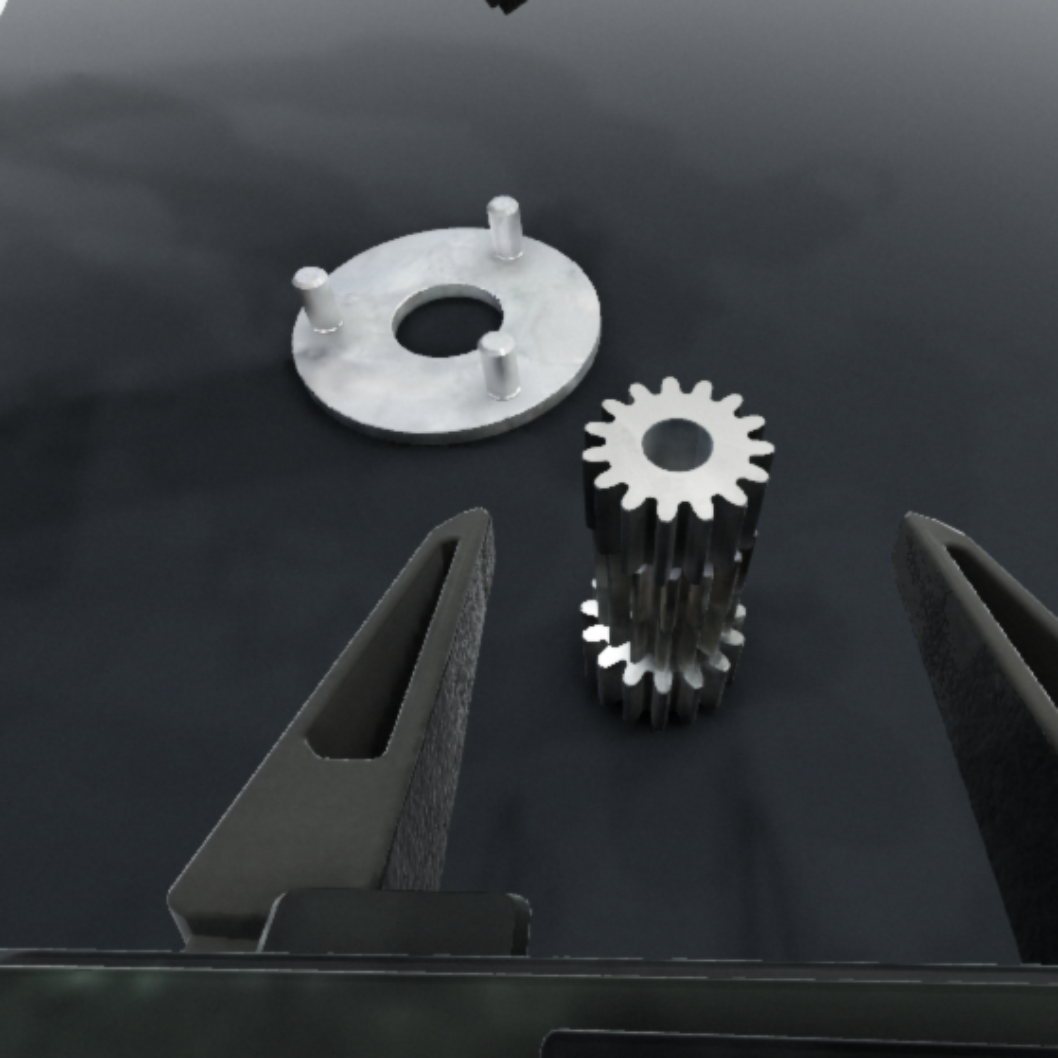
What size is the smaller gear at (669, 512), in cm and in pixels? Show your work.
Physical size ≈ 4.4 cm
Edge pixels: (660, 586), (686, 393)
Size in pixels = √((686 - 660)² + (586 - 393)²) = 195 px
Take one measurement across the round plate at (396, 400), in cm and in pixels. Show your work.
Physical size ≈ 13.6 cm
Edge pixels: (305, 386), (590, 281)
Size in pixels = √((590 - 305)² + (386 - 281)²) = 304 px
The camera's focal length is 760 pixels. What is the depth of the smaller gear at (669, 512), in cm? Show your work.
Distance = focal length × physical size / size in pixels = 760 × 4.4 / 195 = 17.1 cm
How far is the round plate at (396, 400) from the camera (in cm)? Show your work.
Distance = focal length × physical size / size in pixels = 760 × 13.6 / 304 = 34.0 cm
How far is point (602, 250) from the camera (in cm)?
38.0
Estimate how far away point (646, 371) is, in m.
0.332
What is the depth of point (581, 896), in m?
0.216
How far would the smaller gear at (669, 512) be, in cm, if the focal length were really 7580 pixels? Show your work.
Distance = focal length × physical size / size in pixels = 7580 × 4.4 / 195 = 171.0 cm
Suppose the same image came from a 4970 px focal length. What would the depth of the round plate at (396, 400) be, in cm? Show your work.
Distance = focal length × physical size / size in pixels = 4970 × 13.6 / 304 = 222.3 cm
